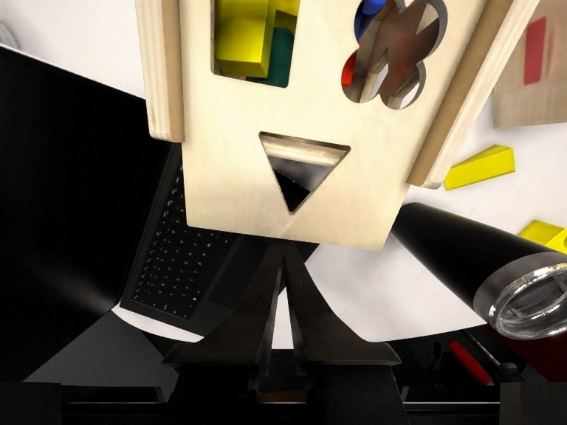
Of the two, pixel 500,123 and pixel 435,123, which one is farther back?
pixel 500,123
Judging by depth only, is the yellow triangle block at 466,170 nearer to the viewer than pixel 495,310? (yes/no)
No
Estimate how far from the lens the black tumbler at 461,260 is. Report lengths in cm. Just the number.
14.0
